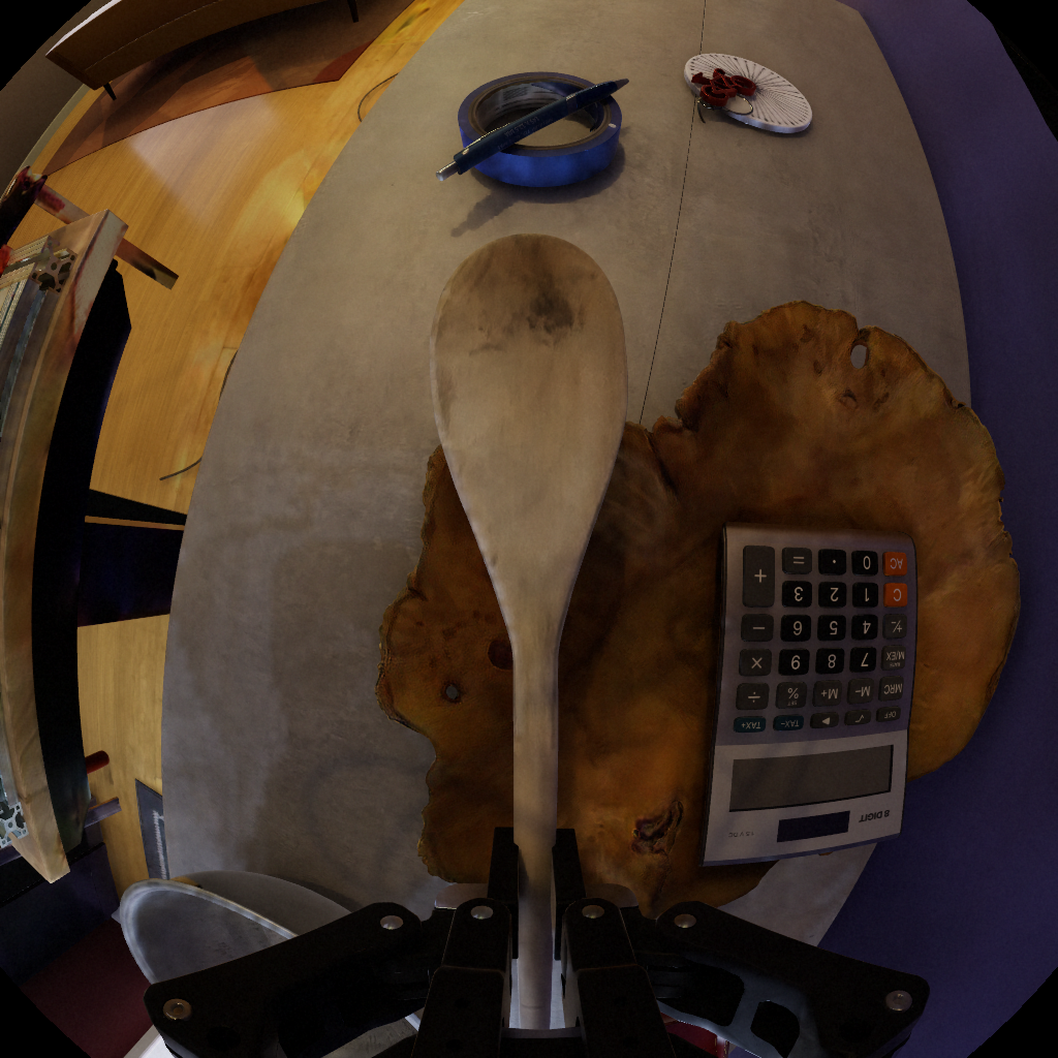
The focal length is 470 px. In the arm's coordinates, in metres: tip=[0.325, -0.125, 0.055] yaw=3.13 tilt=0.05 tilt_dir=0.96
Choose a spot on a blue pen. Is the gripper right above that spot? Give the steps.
Blue pen: at (585, 97)
Where the gripper would land: (537, 771)
Offset right in the image ≈ 0.028 m
Offset up in the image ≈ 0.344 m
Image right, in the arm's axes = (cos(yaw), sin(yaw)) = (cos(3.13), sin(3.13)) = (-1.000, 0.012)
Image up, in the arm's axes = (-sin(yaw), cos(yaw)) = (-0.012, -1.000)
Move = offset right · image right + offset up · image up = 0.028 · (-1.000, 0.012) + 0.344 · (-0.012, -1.000) = (-0.032, -0.344) m
Target = tip + move = (0.325, -0.125) + (-0.032, -0.344) = (0.293, -0.469) m
Length of the move = √((-0.032)² + (-0.344)²) = 0.345 m
Lined up (within 0.02 m)? 0.345 ≥ 0.02, so no
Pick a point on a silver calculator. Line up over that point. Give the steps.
Silver calculator: at (798, 795)
Where the gripper would land: (537, 771)
Offset right in the image ≈ 0.108 m
Offset up in the image ≈ -0.011 m
Image right, in the arm's axes = (cos(yaw), sin(yaw)) = (cos(3.13), sin(3.13)) = (-1.000, 0.012)
Image up, in the arm's axes = (-sin(yaw), cos(yaw)) = (-0.012, -1.000)
Move = offset right · image right + offset up · image up = 0.108 · (-1.000, 0.012) + (-0.011) · (-0.012, -1.000) = (-0.108, 0.012) m
Target = tip + move = (0.325, -0.125) + (-0.108, 0.012) = (0.217, -0.113) m
Length of the move = √((-0.108)² + 0.012²) = 0.109 m
Lined up already (within 0.02 m)? 0.109 ≥ 0.02, so no
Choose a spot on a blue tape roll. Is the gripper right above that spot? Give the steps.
Blue tape roll: at (528, 170)
Where the gripper would land: (537, 771)
Offset right in the image ≈ -0.004 m
Offset up in the image ≈ 0.296 m
Image right, in the arm's axes = (cos(yaw), sin(yaw)) = (cos(3.13), sin(3.13)) = (-1.000, 0.012)
Image up, in the arm's axes = (-sin(yaw), cos(yaw)) = (-0.012, -1.000)
Move = offset right · image right + offset up · image up = -0.004 · (-1.000, 0.012) + 0.296 · (-0.012, -1.000) = (0.000, -0.296) m
Target = tip + move = (0.325, -0.125) + (0.000, -0.296) = (0.325, -0.421) m
Length of the move = √(0.000² + (-0.296)²) = 0.296 m
Lined up (within 0.02 m)? 0.296 ≥ 0.02, so no
